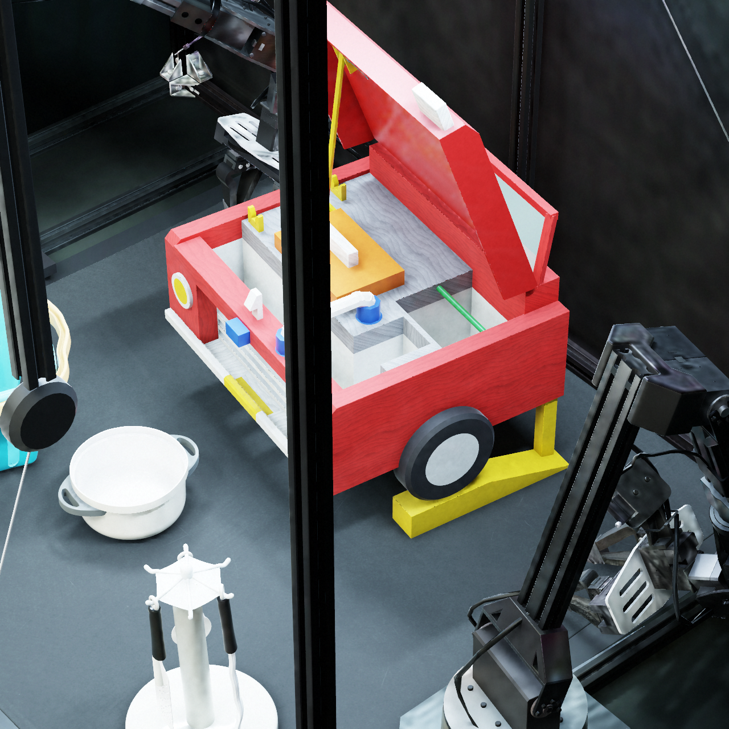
Q: Where along the depth axis is the thin rod at (335, 120), counting from the camera? Reply in plain English.
A: 7.6 ft.
Q: For this image, is the camera closer to the white curved bar at (369, 307) or not, when compared with the spot at pixel (119, 156)?
A: Yes
Q: Which is at a greater distance from the camera, the spot at pixel (80, 445) or the black-handled perforated utensil at (160, 697)? Reply in plain English.
A: I'd go with the spot at pixel (80, 445).
Q: quick q: the pot at (139, 503) farther from cam than the toy serving spoon at (228, 624)?
A: Yes
Q: Could you estimate how far the spot at pixel (139, 84) is from the camera? Reply in plain English.
A: Looks like 9.4 ft.
Q: Distance of the spot at pixel (88, 532) from the lens? Reply in plain English.
A: Around 7.5 ft.
